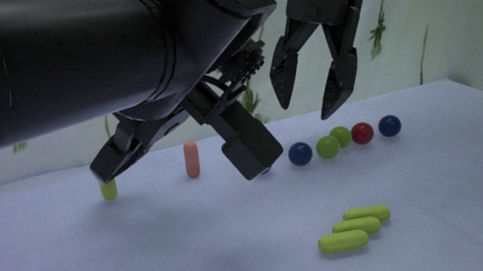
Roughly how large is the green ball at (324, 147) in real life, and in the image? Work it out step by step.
Real span: about 3.4 cm
Opposite edges: (315, 147), (340, 147)
Span in the image = 340 - 315 = 25 px
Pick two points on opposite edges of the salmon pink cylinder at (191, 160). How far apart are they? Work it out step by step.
Real span: about 5.2 cm
Opposite edges: (189, 141), (194, 178)
Span in the image = sqrt((194 - 189)^2 + (178 - 141)^2) = 37 px
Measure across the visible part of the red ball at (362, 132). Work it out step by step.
Real span: about 3.4 cm
Opposite edges: (362, 122), (362, 145)
Span in the image = 145 - 122 = 23 px
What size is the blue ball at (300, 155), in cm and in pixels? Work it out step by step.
Real span: about 3.4 cm
Opposite edges: (300, 141), (300, 166)
Span in the image = 166 - 141 = 25 px
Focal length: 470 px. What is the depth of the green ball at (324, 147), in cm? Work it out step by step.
Depth = focal length * real span / span in the image = 470 * 3.4 / 25 = 63.9 cm
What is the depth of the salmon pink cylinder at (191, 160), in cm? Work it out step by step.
Depth = focal length * real span / span in the image = 470 * 5.2 / 37 = 66.1 cm
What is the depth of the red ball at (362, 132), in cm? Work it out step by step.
Depth = focal length * real span / span in the image = 470 * 3.4 / 23 = 69.5 cm
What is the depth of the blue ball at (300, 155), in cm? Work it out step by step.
Depth = focal length * real span / span in the image = 470 * 3.4 / 25 = 63.9 cm
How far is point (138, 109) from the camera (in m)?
0.348
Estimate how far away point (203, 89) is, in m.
0.483
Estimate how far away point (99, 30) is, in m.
0.243
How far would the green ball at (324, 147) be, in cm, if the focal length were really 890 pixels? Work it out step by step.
Depth = focal length * real span / span in the image = 890 * 3.4 / 25 = 121.0 cm
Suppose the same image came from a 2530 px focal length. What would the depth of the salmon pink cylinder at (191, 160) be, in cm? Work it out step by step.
Depth = focal length * real span / span in the image = 2530 * 5.2 / 37 = 355.6 cm
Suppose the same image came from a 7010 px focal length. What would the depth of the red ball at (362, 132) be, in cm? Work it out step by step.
Depth = focal length * real span / span in the image = 7010 * 3.4 / 23 = 1036.3 cm
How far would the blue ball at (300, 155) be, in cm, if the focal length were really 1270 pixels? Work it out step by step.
Depth = focal length * real span / span in the image = 1270 * 3.4 / 25 = 172.7 cm
